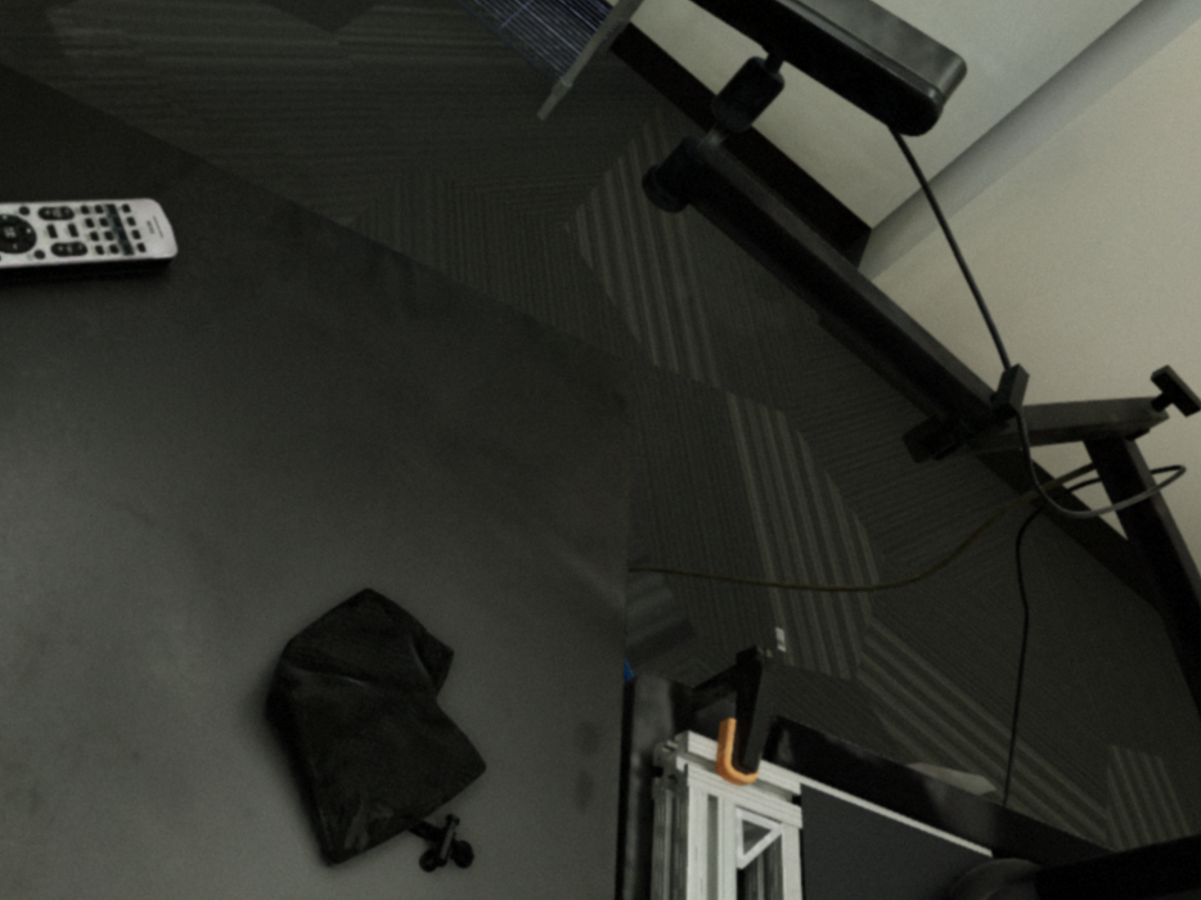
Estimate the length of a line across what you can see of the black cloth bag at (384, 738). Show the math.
Real size: about 15.0 cm
Edge pixels: (331, 609), (437, 866)
Size in pixels = sqrt((437 - 331)^2 + (866 - 609)^2) = 278 px
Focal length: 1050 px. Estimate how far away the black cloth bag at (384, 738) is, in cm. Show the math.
Distance from the camera = focal length * real size / size in pixels = 1050 * 15.0 / 278 = 56.7 cm
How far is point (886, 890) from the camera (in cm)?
69.4
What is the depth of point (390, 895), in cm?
54.5
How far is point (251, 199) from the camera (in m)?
0.75
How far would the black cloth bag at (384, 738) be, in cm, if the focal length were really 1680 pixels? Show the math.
Distance from the camera = focal length * real size / size in pixels = 1680 * 15.0 / 278 = 90.6 cm
